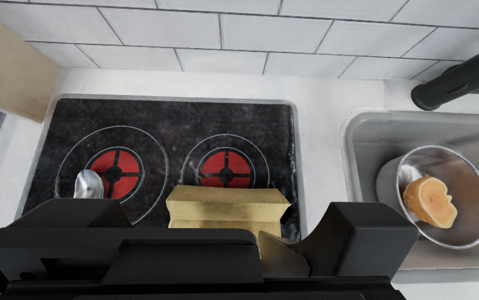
1. Operator question: how far should I jog the arm left/right and up/down to center on the spot at pixel (x=300, y=180) (cm)?
7.7 right, 2.7 up
2. in gripper frame, up/down to the spot at pixel (x=302, y=169) (cm)?
3.4 up
3. Is the orange food at (x=430, y=197) inside 18cm of the manipulator's finger tips?
No
4. Work out how far the gripper fingertips are from the spot at pixel (x=358, y=69). (Unit: cm) Digits only.
23.9
